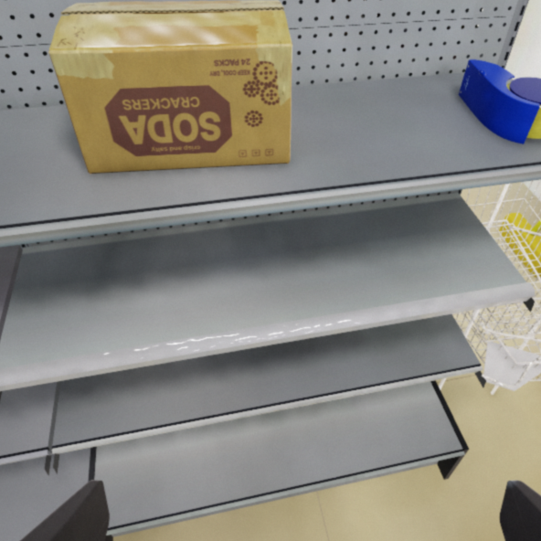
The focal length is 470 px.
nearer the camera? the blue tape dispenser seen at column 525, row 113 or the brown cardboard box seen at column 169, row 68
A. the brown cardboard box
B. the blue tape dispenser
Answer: A
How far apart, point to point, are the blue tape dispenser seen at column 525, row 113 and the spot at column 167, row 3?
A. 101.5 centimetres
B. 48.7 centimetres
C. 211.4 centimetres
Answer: B
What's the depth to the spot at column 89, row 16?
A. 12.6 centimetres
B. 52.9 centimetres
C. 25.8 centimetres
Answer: B
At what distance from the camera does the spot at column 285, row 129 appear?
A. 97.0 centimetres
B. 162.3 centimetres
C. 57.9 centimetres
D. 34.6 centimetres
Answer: C
